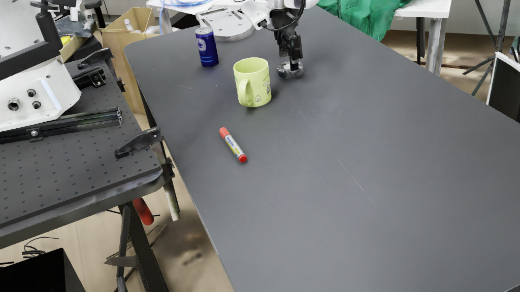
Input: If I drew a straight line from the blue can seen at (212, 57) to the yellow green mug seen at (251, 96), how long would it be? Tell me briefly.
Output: The distance is about 0.28 meters.
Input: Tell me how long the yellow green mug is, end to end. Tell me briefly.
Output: I'd guess 0.13 meters.
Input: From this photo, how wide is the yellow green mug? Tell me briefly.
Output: Approximately 0.08 meters.
